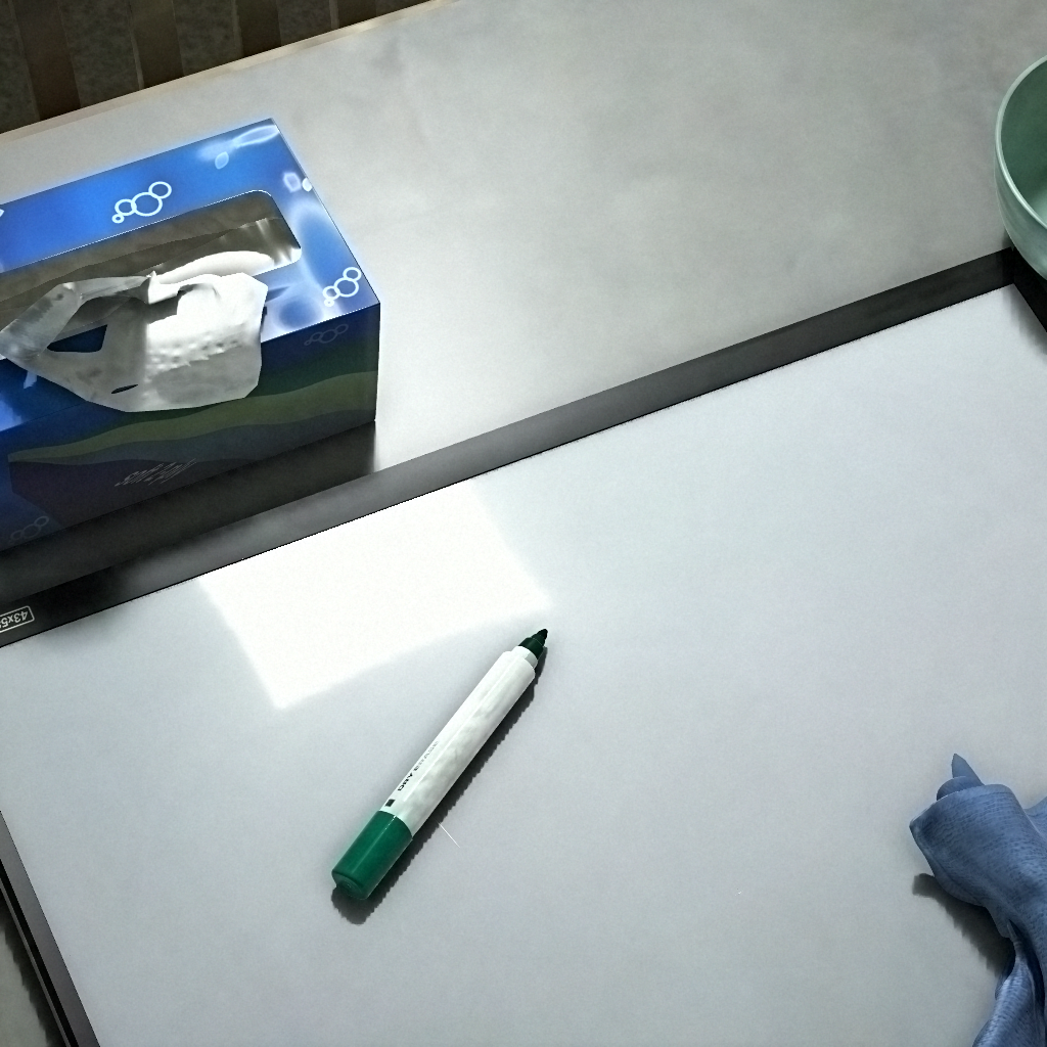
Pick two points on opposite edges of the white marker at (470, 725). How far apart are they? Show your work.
True size ≈ 1.8 cm
Endpoints: (455, 713), (487, 739)
Apparent size = √((487 - 455)² + (739 - 713)²) = 41 px
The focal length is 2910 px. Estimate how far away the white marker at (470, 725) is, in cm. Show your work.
Distance = focal length · true size / apparent size = 2910 · 1.8 / 41 = 127.8 cm
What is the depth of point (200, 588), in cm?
132.1
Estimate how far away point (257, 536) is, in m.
1.335
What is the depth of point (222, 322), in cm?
129.2
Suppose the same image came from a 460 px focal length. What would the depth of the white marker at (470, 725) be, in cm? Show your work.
Distance = focal length · true size / apparent size = 460 · 1.8 / 41 = 20.2 cm
